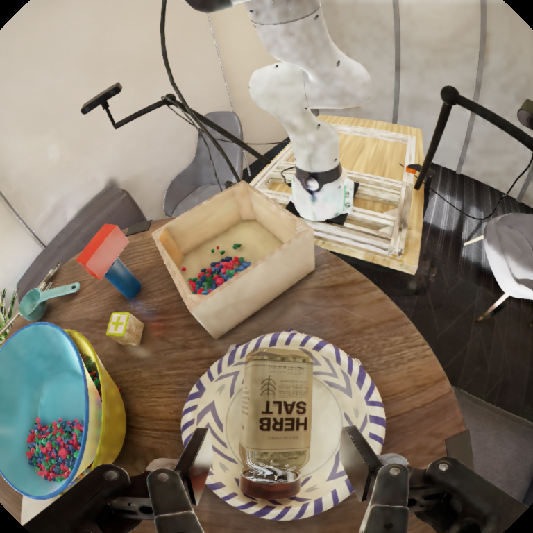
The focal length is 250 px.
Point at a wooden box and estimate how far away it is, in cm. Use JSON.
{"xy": [281, 253], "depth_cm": 21.7}
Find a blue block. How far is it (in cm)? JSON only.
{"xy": [132, 284], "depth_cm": 28.4}
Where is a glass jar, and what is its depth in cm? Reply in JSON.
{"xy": [289, 441], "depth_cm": 12.5}
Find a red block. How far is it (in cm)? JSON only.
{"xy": [91, 257], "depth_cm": 22.2}
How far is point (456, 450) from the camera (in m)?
0.123
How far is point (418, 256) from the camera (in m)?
0.542
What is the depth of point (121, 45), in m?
0.840
